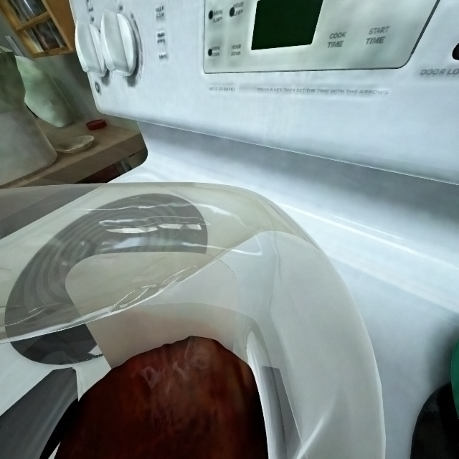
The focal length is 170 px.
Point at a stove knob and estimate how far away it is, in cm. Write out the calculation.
Pixel: (118, 46)
Opposite edges: (101, 42), (134, 42)
Span in the image = 134 - 101 = 33 px
Physical span ≈ 3.5 cm
Distance from the camera = focal length * physical span / span in the image = 170 * 3.5 / 33 = 18.0 cm
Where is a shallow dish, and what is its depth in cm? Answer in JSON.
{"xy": [67, 145], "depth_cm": 50.3}
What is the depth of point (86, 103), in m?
0.65
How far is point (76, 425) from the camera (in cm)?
6.0
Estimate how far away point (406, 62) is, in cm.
8.6
